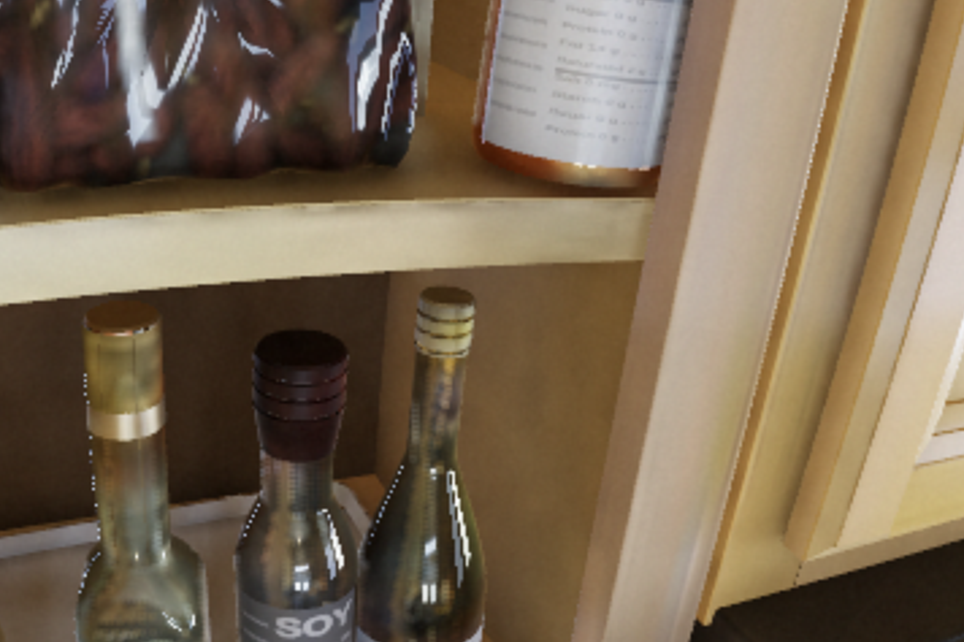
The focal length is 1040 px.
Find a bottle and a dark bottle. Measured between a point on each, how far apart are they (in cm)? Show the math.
Bottle: at (418, 513), depth ≈ 36.6 cm
Dark bottle: at (315, 613), depth ≈ 34.0 cm
Offset in the image plane ≈ 4.6 cm
Depth offset = 36.6 − 34.0 = 2.6 cm
Straight-line distance = √(offset in the image plane² + depth offset²) = √(4.6² + 2.6²) = 5.3 cm
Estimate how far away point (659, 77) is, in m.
0.292
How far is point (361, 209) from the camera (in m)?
0.261
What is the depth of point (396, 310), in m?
0.562
